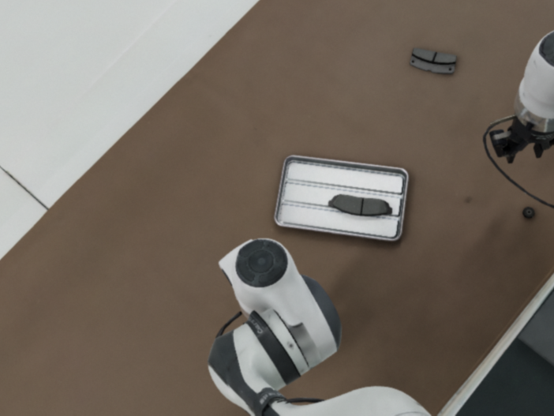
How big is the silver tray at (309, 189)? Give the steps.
True size ≈ 23.9 cm
Opposite edges: (278, 190), (405, 206)
Size in pixels = √((405 - 278)² + (206 - 190)²) = 128 px
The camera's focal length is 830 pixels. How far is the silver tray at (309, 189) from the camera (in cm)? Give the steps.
Distance = focal length · true size / size in pixels = 830 · 23.9 / 128 = 155.0 cm
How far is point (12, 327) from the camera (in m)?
1.55
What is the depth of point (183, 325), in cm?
151.7
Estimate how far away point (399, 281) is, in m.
1.51
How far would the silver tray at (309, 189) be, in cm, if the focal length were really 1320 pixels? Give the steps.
Distance = focal length · true size / size in pixels = 1320 · 23.9 / 128 = 246.5 cm
